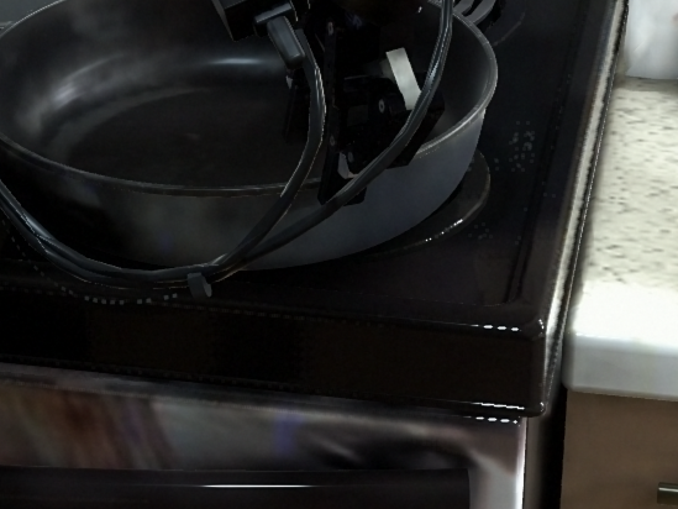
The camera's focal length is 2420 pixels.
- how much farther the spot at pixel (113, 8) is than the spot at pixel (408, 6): 1.0 feet.
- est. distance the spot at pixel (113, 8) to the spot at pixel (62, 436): 0.9 feet.
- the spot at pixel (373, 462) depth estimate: 3.9 feet.
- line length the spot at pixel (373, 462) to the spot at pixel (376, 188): 0.4 feet.
